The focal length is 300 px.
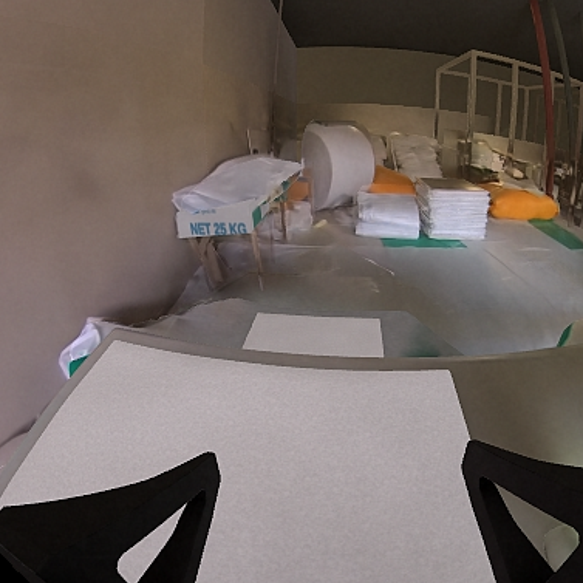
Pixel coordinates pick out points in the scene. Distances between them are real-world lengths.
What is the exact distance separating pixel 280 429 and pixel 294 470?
46mm

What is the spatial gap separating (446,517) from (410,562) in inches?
1.84

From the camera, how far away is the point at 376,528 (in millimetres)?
176

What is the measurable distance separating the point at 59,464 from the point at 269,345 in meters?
0.754

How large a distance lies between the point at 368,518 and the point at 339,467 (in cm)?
5.3

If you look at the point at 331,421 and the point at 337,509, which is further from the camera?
the point at 331,421

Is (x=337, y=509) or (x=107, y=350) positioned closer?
(x=337, y=509)

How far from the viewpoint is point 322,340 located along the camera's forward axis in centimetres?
95.0

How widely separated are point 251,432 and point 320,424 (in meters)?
0.065

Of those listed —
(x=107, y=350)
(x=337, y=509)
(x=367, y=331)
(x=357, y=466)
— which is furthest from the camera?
(x=367, y=331)

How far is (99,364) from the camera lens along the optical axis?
13.40 inches

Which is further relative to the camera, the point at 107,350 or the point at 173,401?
the point at 107,350

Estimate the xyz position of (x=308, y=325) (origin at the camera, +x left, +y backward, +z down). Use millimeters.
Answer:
(-56, -1022, 115)

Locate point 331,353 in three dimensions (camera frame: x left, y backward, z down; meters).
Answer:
(-0.118, -0.899, 0.187)

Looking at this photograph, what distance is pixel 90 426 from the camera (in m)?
0.256

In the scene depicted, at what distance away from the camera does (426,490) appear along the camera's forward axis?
0.194 meters

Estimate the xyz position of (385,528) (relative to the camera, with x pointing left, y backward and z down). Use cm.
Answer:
(-6.3, -17.4, 18.1)

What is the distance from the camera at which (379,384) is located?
0.990ft

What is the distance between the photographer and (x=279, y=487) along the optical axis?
0.214m

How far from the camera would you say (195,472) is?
3.12 inches

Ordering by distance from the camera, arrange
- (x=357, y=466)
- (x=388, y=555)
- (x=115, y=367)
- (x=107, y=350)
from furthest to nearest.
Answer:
(x=107, y=350), (x=115, y=367), (x=357, y=466), (x=388, y=555)

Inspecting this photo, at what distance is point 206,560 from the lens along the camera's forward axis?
158mm

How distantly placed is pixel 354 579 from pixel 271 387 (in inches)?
8.04
